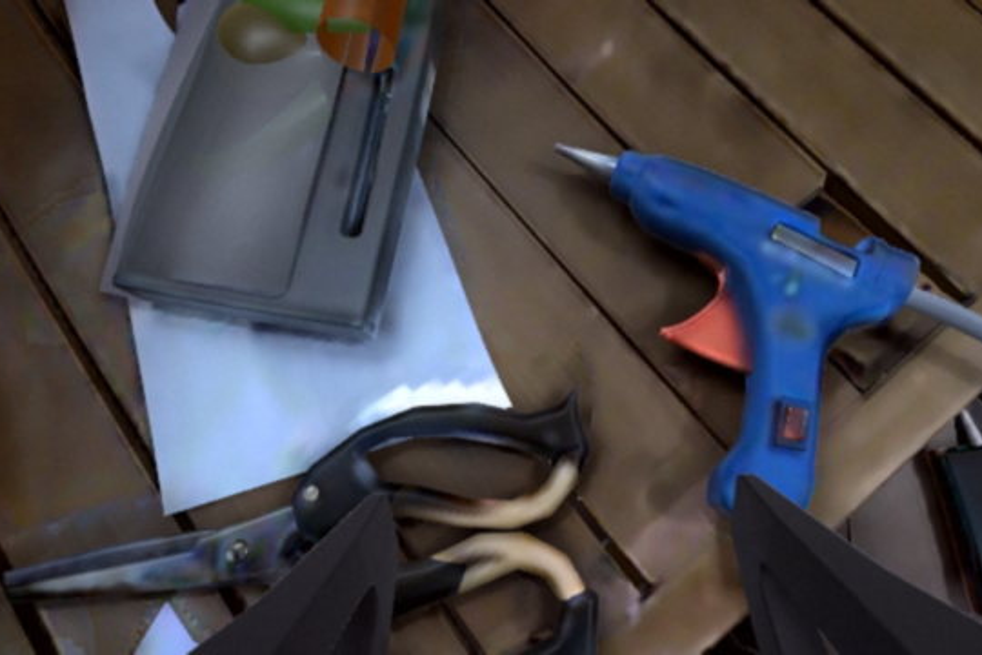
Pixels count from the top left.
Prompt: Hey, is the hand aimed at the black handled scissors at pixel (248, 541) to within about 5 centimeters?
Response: no

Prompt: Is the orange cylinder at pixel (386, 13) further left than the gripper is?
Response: yes

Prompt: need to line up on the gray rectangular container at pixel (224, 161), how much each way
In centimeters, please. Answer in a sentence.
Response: Before approaching the gray rectangular container at pixel (224, 161), the arm must first move 10.7 centimeters left and 3.1 centimeters up.

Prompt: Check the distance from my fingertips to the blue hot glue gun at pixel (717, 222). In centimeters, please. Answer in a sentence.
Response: The separation between the fingertips and the blue hot glue gun at pixel (717, 222) measures 12.0 centimeters.

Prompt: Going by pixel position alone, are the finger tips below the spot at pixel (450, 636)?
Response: No.

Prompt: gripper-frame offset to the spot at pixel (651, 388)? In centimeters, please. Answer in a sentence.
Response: In the end effector's own frame, reaching the spot at pixel (651, 388) takes a move of 3.6 centimeters right, 4.0 centimeters down and 9.3 centimeters forward.

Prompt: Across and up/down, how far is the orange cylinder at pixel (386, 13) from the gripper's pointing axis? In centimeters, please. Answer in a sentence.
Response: In the end effector's frame, pointing the fingers straight at the orange cylinder at pixel (386, 13) calls for a shift of 5.2 centimeters left and 7.4 centimeters up.

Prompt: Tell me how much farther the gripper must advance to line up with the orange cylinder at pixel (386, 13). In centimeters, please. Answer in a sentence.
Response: Measured along the approach axis, the fingertips are short of the orange cylinder at pixel (386, 13) by 15.2 centimeters.

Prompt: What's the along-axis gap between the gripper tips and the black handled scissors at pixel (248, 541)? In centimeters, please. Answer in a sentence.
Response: In the pointing direction, the distance still to close between the jaws and the black handled scissors at pixel (248, 541) is 5.7 centimeters.

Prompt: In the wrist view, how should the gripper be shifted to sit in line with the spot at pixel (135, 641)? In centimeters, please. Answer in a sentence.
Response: The alignment correction needed for the spot at pixel (135, 641) in the end effector's frame is 13.0 centimeters left and 9.6 centimeters down.

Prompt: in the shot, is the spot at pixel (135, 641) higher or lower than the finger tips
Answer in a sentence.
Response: In the shot, the spot at pixel (135, 641) appears lower than the finger tips.

